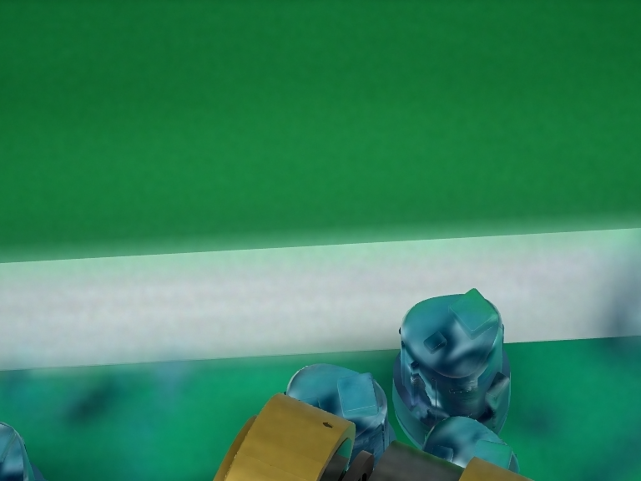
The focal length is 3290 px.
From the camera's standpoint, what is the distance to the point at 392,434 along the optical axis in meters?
1.224

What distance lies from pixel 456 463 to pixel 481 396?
0.144ft

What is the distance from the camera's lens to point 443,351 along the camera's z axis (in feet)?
3.914

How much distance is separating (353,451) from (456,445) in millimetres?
38

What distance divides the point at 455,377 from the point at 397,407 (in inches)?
2.33

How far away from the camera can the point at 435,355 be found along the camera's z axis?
46.94 inches

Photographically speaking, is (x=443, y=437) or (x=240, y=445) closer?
(x=240, y=445)

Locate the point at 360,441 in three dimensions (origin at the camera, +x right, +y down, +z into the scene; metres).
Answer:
(0.015, 0.072, 1.182)

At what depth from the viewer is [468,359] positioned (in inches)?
46.89

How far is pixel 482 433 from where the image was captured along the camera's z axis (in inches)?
46.37

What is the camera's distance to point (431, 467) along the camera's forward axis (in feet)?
2.277

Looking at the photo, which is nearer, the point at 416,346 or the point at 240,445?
the point at 240,445

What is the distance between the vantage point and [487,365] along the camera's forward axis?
119.4 centimetres

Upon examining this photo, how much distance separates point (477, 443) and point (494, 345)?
0.142 feet

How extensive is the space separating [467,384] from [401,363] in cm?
3.3

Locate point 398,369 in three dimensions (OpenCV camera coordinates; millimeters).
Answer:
(29, 48, 1235)

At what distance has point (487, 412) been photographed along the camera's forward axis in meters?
1.224

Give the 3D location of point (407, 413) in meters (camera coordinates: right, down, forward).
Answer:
(0.033, 0.065, 1.233)

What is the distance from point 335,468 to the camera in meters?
0.687

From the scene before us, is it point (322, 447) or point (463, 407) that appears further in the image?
point (463, 407)
